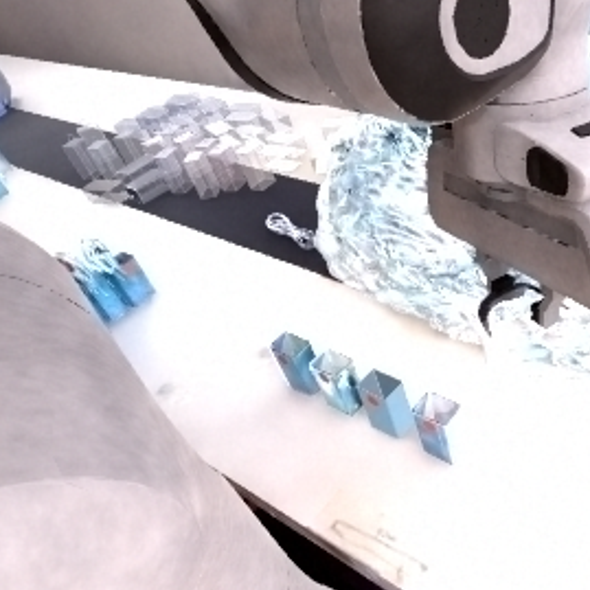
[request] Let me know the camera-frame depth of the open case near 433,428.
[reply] The range from the camera to the open case near 433,428 is 0.510 m.
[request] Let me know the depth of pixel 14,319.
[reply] The range from the camera to pixel 14,319 is 0.205 m.
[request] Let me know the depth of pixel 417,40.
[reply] The range from the camera to pixel 417,40 is 0.241 m.
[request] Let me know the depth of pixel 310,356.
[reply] The range from the camera to pixel 310,356 is 0.658 m.
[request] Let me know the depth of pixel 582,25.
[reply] The range from the camera to pixel 582,25 is 0.295 m.
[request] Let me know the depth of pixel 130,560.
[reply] The range from the camera to pixel 130,560 is 0.152 m.
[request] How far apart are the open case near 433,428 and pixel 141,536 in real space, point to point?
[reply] From the open case near 433,428 to pixel 141,536 it is 0.400 m.
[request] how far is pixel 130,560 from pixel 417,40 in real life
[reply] Measured in 3D, the distance from pixel 417,40 to pixel 130,560 is 0.216 m.
